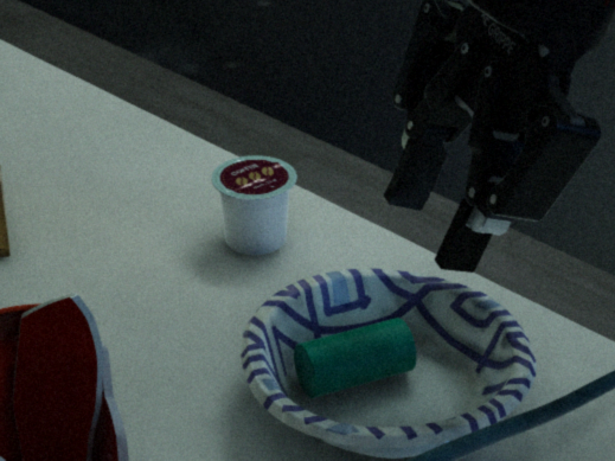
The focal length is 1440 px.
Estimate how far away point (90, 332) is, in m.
0.629
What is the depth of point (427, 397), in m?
0.761
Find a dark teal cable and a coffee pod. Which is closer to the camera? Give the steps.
Dark teal cable: at (443, 450), depth ≈ 57.2 cm
Coffee pod: at (268, 189), depth ≈ 85.5 cm
Depths: 57.2 < 85.5
Closer: dark teal cable
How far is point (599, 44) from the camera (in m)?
0.678
